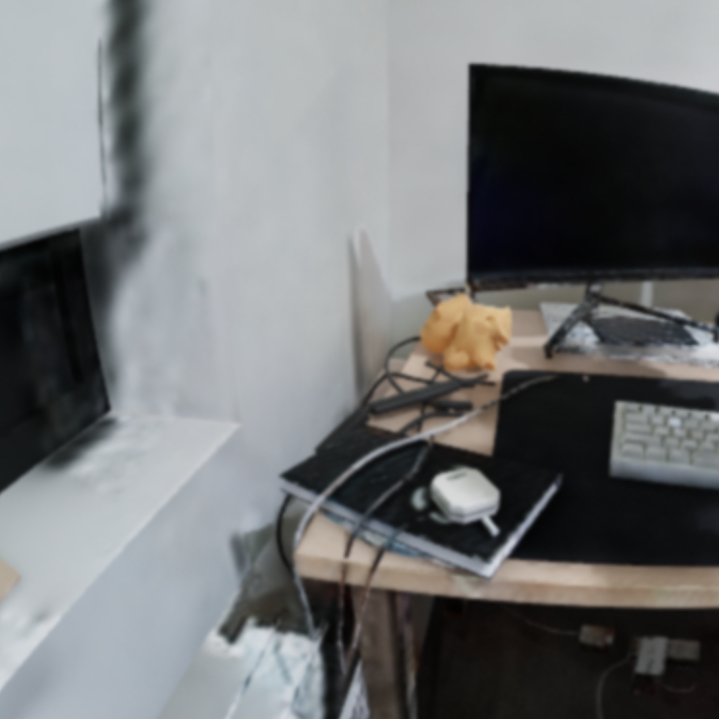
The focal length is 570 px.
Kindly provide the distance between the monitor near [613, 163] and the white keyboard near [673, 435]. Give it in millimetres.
431 millimetres

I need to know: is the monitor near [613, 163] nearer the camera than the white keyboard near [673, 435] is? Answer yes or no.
No

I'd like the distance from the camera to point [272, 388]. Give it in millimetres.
680 millimetres

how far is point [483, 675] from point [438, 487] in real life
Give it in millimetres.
907 millimetres

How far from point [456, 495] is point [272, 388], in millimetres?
321 millimetres

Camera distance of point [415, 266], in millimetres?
1204 millimetres

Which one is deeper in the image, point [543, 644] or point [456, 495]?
Point [543, 644]

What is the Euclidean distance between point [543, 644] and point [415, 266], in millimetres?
917 millimetres

